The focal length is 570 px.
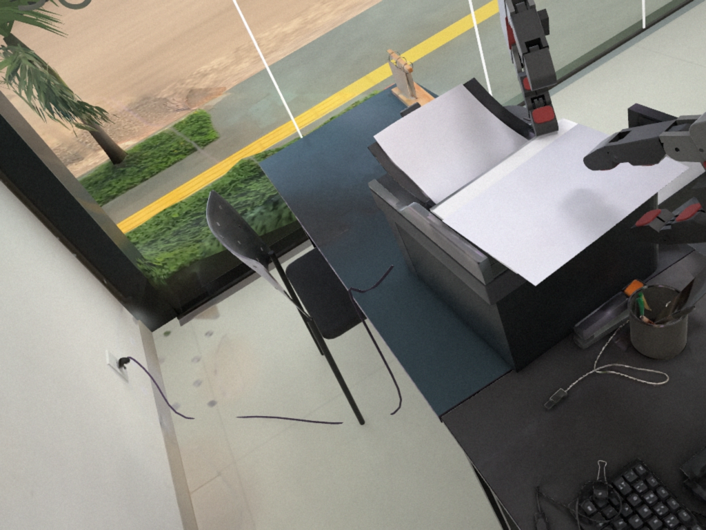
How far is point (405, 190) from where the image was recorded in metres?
1.12

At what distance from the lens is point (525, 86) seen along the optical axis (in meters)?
1.02

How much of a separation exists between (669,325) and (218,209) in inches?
48.40

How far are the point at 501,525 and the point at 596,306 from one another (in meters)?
0.72

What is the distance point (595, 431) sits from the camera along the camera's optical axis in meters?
0.94

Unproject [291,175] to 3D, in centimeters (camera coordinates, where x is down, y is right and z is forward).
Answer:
(-28.6, -19.5, 183.3)

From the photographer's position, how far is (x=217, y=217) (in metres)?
1.67

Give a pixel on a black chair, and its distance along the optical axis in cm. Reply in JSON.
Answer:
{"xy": [222, 219], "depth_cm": 169.3}

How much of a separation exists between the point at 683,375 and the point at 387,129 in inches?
26.92

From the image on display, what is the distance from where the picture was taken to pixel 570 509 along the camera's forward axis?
0.86 metres

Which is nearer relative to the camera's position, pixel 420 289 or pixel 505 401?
pixel 505 401

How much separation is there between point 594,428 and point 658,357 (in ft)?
0.56

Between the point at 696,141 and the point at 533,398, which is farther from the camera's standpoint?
the point at 533,398

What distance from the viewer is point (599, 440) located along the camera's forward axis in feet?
3.04

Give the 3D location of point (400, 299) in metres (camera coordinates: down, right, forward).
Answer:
(0.079, 0.108, 1.293)

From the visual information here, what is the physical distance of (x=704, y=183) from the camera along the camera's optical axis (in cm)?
65.3

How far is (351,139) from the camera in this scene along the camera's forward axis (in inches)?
72.97

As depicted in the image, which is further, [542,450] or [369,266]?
[369,266]
